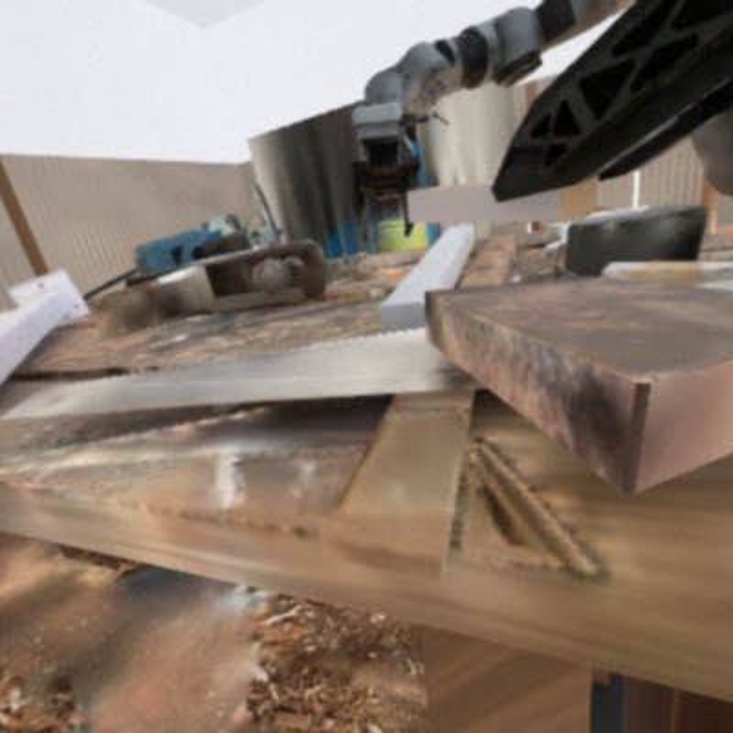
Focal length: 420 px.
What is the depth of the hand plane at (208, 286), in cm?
45.3
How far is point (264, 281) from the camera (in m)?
0.41
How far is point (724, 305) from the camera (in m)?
0.12
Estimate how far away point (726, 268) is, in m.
0.23
